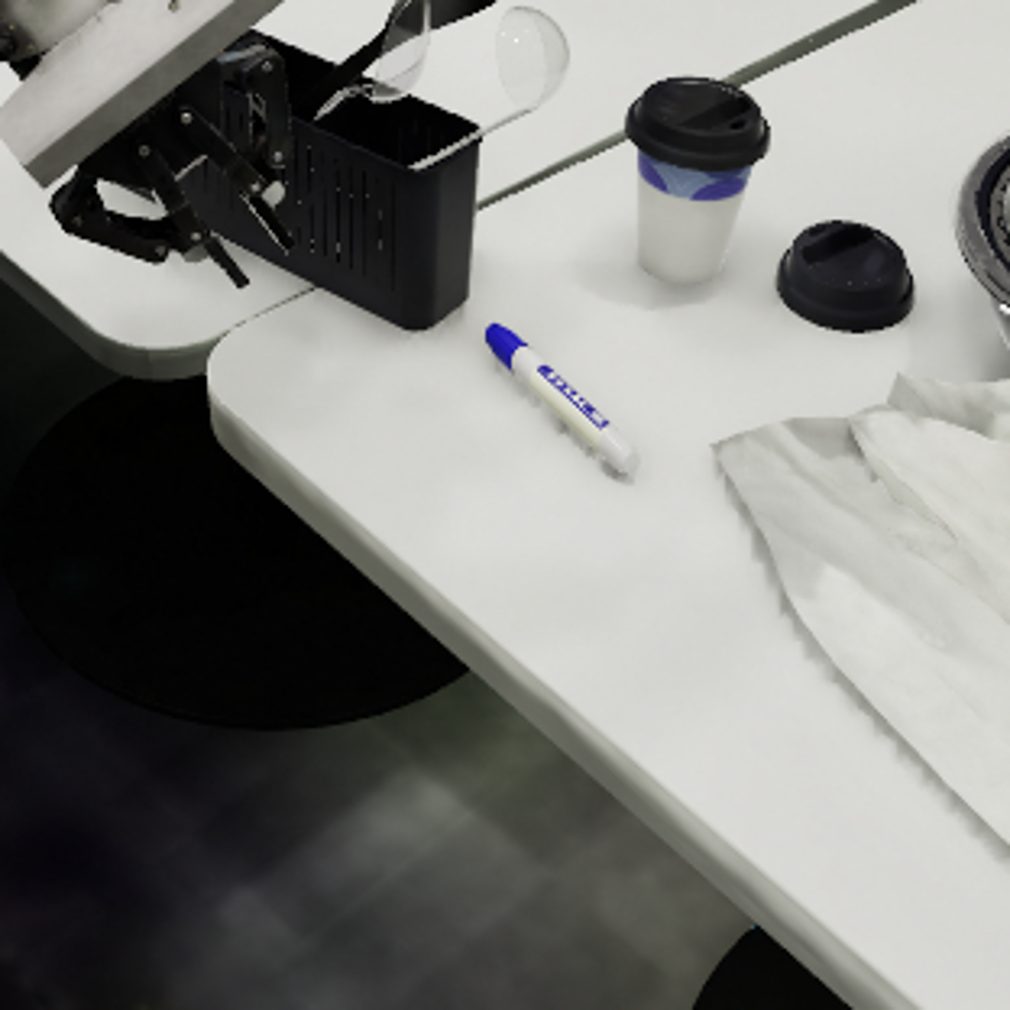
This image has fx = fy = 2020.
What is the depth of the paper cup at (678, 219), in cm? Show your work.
Actual size ≈ 5.5 cm
Edge pixels: (638, 214), (734, 227)
Size in pixels = √((734 - 638)² + (227 - 214)²) = 97 px
Distance = focal length · actual size / size in pixels = 2020 · 5.5 / 97 = 114.5 cm
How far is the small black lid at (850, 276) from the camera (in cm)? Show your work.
Actual size ≈ 7.6 cm
Edge pixels: (774, 276), (912, 276)
Size in pixels = 912 - 774 = 138 px
Distance = focal length · actual size / size in pixels = 2020 · 7.6 / 138 = 111.2 cm
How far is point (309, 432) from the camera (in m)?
1.080
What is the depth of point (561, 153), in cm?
129.0
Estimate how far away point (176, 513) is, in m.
2.070
